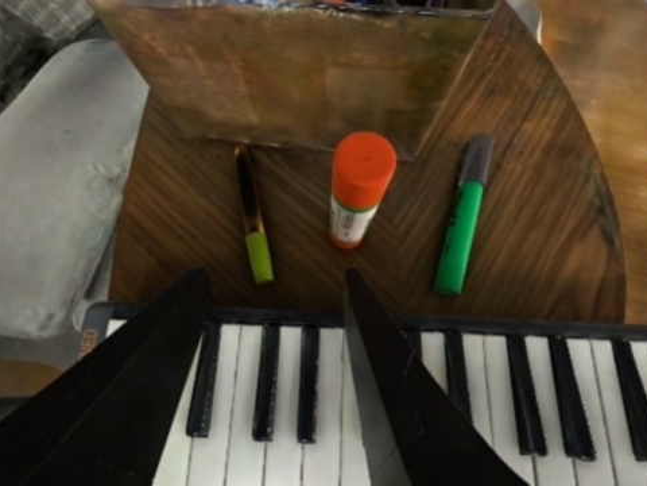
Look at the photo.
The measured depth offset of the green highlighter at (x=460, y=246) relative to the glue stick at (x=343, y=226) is 3.0 cm.
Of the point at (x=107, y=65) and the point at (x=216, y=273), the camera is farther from the point at (x=107, y=65).
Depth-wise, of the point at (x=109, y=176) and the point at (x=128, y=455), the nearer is the point at (x=128, y=455).
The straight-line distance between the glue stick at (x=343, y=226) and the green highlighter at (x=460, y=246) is 8.9 cm.
